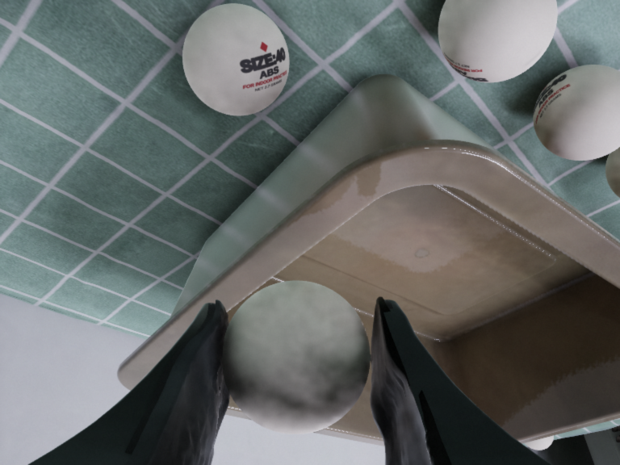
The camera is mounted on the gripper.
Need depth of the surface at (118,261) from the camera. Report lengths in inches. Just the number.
12.5

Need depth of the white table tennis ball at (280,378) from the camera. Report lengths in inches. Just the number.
4.3

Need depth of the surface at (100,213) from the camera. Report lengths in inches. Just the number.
11.0

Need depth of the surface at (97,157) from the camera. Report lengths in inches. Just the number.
9.6

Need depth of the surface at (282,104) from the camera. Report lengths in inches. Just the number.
8.7

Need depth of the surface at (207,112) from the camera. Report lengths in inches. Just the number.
8.8

